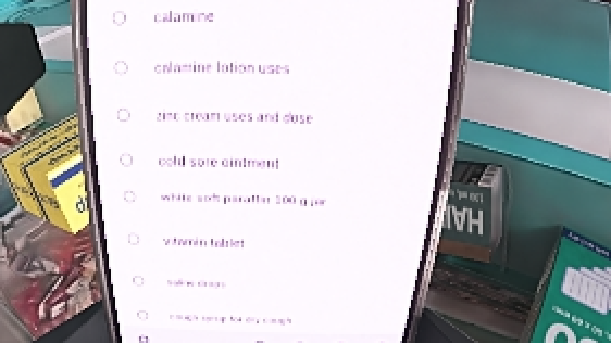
Query: Do I correct left or right to get aligned with the white cabinet drawer at pixel (527, 113)?
Result: Right.
Query: Determine the axial distance between the fingertips and the white cabinet drawer at pixel (527, 113).
Result: 0.286 metres.
